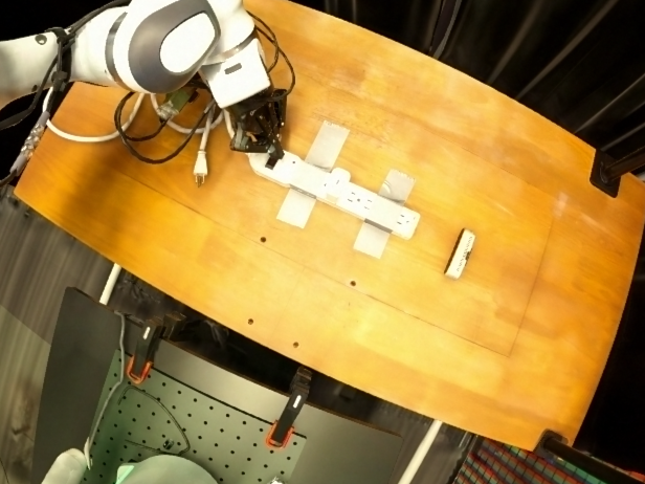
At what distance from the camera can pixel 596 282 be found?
0.641m

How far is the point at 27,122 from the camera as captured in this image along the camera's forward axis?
0.646 metres

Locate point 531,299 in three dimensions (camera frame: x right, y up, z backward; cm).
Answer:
(36.2, -10.2, -63.7)

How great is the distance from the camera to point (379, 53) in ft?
2.286

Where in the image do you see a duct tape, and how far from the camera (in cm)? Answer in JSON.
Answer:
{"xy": [387, 205], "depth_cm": 62.6}

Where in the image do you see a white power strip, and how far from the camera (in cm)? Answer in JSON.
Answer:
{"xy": [361, 199], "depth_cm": 62.9}

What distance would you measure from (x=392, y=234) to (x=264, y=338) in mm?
264

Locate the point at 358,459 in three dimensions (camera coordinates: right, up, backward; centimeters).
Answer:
(4.9, -31.6, -53.0)

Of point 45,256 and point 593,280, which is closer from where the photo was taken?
point 593,280

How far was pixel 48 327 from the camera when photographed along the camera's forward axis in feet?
4.399

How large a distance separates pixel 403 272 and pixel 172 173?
42.4cm

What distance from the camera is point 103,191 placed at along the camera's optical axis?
654 mm

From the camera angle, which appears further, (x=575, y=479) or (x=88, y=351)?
(x=575, y=479)

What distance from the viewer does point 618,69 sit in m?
0.497

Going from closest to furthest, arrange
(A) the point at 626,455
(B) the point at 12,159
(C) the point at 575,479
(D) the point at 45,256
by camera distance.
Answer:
(A) the point at 626,455 < (B) the point at 12,159 < (C) the point at 575,479 < (D) the point at 45,256

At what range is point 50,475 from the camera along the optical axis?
1.113ft

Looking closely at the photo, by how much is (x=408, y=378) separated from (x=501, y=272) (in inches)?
9.31

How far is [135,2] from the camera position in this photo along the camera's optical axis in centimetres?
32.0

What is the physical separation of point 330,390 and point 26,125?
1.186 meters
